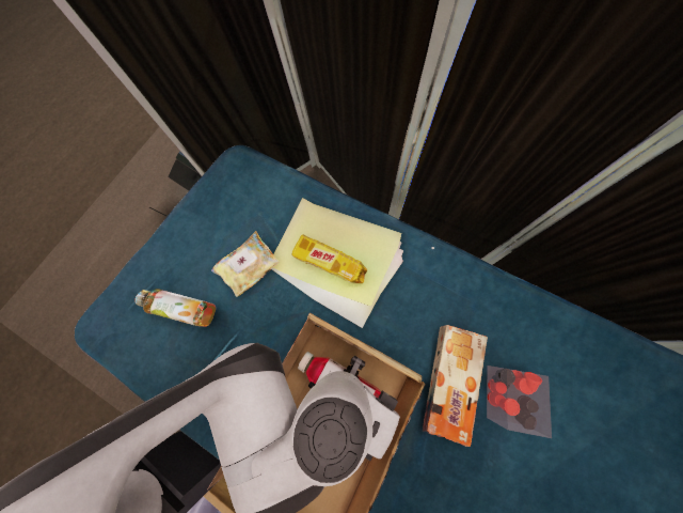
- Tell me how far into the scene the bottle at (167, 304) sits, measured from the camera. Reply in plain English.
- Looks like 635 mm.
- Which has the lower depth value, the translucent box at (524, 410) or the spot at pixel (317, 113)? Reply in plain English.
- That would be the translucent box at (524, 410).
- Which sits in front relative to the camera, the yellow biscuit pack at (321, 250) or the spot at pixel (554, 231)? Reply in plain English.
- The yellow biscuit pack at (321, 250) is the nearer one.
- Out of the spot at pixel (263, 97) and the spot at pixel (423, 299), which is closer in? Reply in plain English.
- Closer: the spot at pixel (423, 299)
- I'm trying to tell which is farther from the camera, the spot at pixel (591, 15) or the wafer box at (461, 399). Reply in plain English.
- The wafer box at (461, 399).
